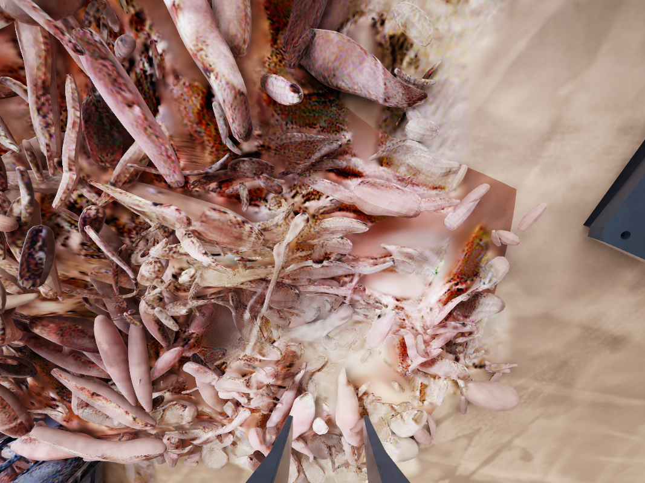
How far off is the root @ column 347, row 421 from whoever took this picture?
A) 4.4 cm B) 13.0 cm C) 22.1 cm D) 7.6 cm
C
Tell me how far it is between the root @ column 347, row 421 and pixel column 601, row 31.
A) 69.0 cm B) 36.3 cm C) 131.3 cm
B
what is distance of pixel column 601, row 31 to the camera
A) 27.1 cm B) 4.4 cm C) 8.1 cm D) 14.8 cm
D
